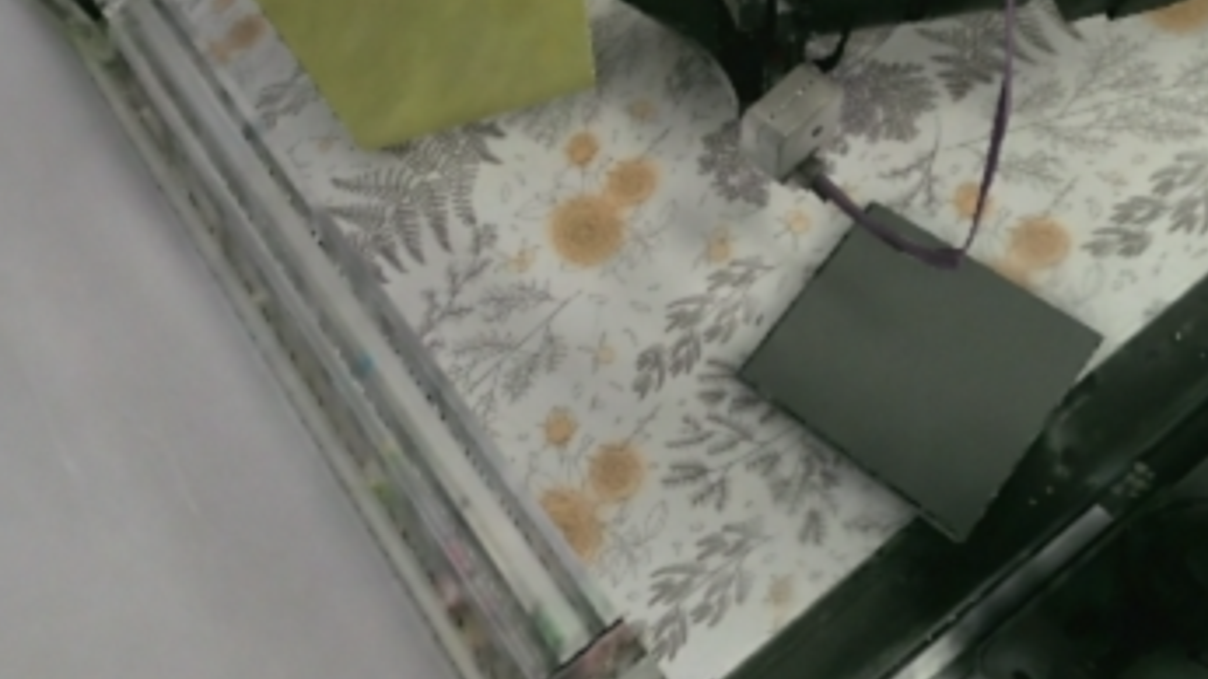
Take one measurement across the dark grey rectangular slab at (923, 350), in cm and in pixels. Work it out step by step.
Real size: about 12.7 cm
Edges: (847, 461), (983, 265)
Size in the image = sqrt((983 - 847)^2 + (461 - 265)^2) = 239 px
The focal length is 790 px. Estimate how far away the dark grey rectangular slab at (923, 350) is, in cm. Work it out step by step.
Distance = focal length * real size / size in the image = 790 * 12.7 / 239 = 42.0 cm
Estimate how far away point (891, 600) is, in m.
0.389
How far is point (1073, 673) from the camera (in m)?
0.336
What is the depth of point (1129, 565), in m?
0.341
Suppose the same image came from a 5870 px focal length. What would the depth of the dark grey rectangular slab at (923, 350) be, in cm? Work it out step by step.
Distance = focal length * real size / size in the image = 5870 * 12.7 / 239 = 311.9 cm
